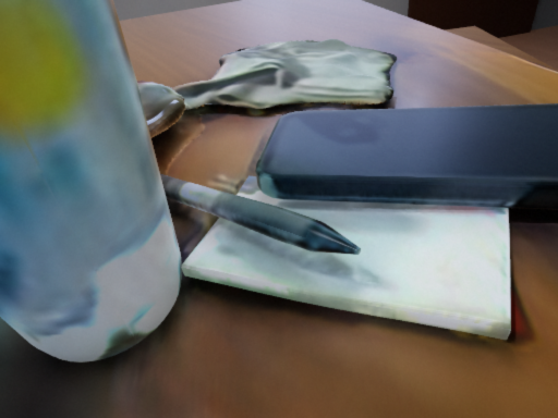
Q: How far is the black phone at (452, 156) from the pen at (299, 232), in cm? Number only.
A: 7.7
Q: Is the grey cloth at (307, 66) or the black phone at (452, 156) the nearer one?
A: black phone
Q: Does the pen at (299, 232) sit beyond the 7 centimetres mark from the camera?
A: yes
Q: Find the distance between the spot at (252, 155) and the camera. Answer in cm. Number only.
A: 20.6
